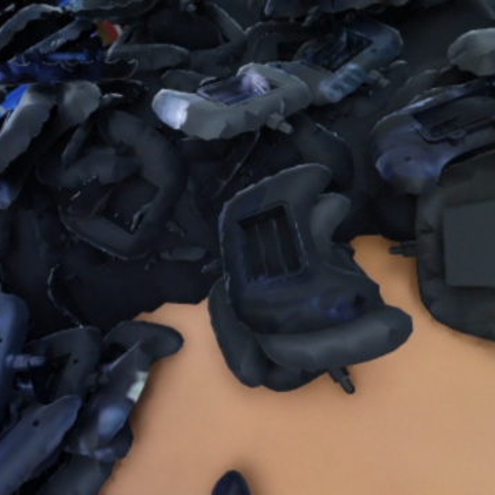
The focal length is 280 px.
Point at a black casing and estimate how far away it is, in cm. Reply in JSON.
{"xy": [264, 297], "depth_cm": 18.0}
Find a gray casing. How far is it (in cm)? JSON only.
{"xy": [248, 106], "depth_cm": 20.4}
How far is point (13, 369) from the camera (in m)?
0.21
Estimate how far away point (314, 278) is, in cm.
17.2
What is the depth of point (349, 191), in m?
0.26
